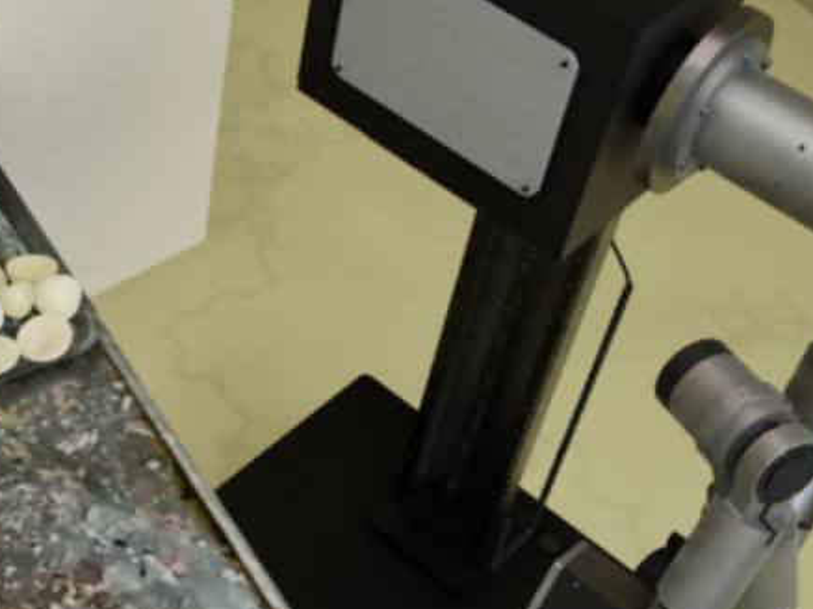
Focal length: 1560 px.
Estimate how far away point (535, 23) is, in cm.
115.0
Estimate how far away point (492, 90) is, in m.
1.206
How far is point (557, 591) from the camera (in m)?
0.995
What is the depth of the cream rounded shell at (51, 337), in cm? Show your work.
Real span: about 4.9 cm
Edges: (16, 337), (71, 337)
Apparent span = 71 - 16 = 55 px
Depth = focal length * real span / apparent span = 1560 * 4.9 / 55 = 139.0 cm
